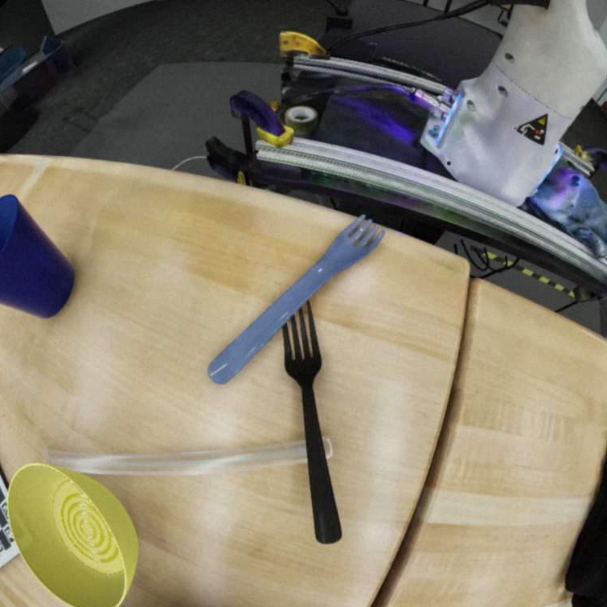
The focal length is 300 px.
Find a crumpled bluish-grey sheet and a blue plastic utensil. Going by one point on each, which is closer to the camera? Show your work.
Crumpled bluish-grey sheet: pixel (576, 208), depth ≈ 27.7 cm
Blue plastic utensil: pixel (219, 373), depth ≈ 19.5 cm
Depths: 19.5 < 27.7
Closer: blue plastic utensil
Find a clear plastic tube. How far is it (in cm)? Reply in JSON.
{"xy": [159, 467], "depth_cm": 16.9}
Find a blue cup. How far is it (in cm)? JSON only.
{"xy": [26, 256], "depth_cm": 14.3}
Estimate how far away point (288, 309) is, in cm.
20.9
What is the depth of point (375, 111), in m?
0.362
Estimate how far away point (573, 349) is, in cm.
22.1
